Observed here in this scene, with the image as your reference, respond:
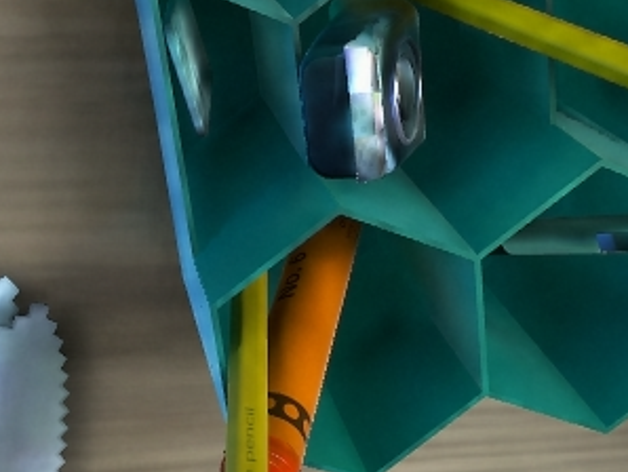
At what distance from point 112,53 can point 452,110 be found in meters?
0.081

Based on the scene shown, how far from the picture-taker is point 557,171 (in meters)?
0.245

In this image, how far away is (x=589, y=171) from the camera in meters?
0.239

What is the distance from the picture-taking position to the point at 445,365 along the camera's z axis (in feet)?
0.874

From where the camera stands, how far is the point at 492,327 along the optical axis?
29.5cm

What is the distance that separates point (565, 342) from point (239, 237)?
8.7 centimetres

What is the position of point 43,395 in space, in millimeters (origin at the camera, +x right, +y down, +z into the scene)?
(-68, 40, 319)

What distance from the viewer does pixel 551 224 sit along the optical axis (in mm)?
276

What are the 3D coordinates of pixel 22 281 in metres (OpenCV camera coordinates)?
(-0.072, 0.011, 0.315)

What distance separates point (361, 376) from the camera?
284 mm

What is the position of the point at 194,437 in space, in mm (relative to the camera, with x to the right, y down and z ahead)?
(-32, 54, 340)

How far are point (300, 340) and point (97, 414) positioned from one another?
0.101 metres

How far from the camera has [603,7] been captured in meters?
0.288

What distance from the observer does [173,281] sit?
32.3 cm

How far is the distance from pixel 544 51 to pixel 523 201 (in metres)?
0.029

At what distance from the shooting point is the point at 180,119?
0.307 m
